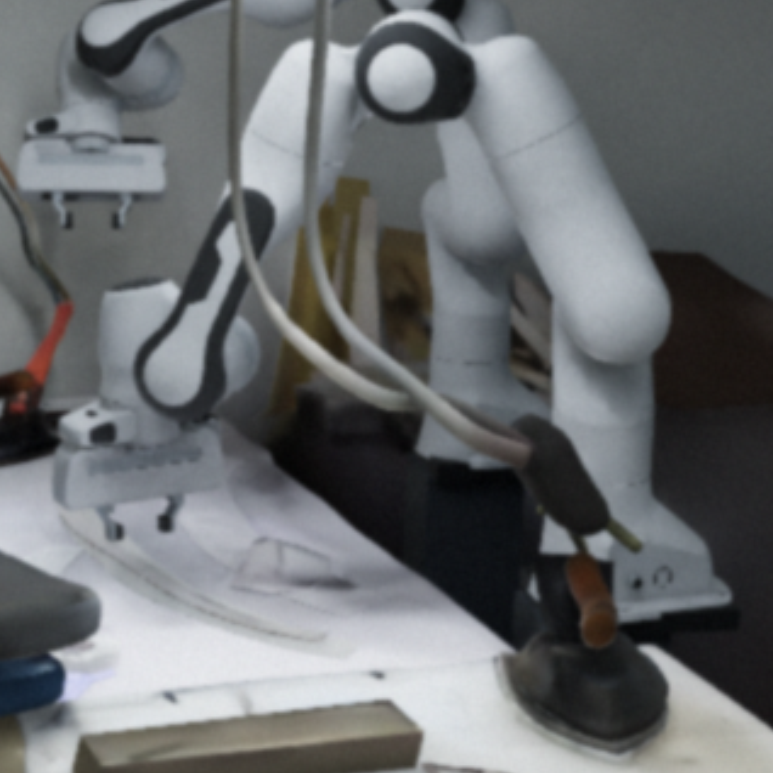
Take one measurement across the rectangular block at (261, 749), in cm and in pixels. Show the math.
Physical size ≈ 28.2 cm
Endpoints: (73, 772), (422, 730)
Apparent size = √((422 - 73)² + (772 - 730)²) = 352 px
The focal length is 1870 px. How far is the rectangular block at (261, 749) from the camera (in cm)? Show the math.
Depth = focal length × physical size / apparent size = 1870 × 28.2 / 352 = 149.8 cm
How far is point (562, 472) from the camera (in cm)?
170.4
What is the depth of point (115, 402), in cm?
207.9
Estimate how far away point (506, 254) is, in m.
2.48
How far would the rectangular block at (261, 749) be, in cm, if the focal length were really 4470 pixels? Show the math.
Depth = focal length × physical size / apparent size = 4470 × 28.2 / 352 = 358.1 cm
